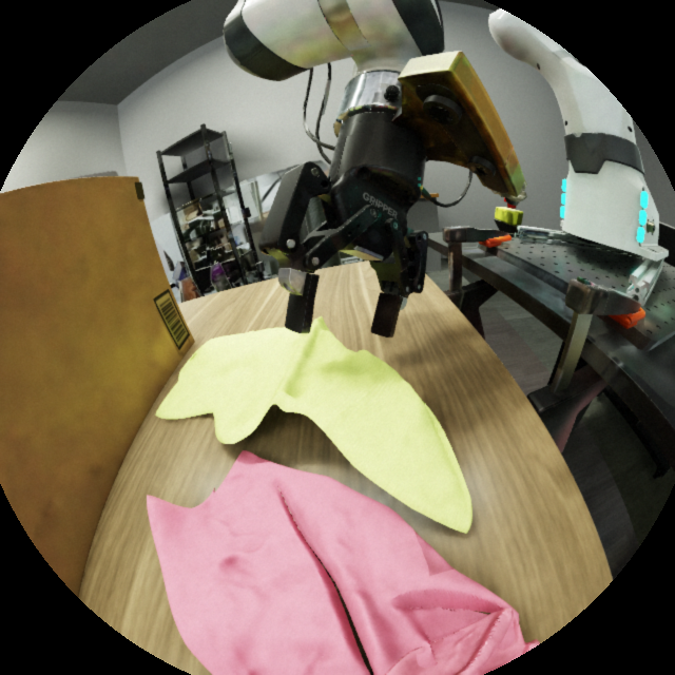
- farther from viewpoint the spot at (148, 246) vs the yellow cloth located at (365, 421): spot at (148, 246)
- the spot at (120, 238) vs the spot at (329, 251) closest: spot at (329, 251)
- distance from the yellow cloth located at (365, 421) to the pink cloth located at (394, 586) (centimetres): 8.4
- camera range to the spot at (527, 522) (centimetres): 8.2
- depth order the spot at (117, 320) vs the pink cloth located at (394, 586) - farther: spot at (117, 320)
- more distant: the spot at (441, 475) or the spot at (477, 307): spot at (477, 307)
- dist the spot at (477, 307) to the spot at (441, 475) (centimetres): 30.0
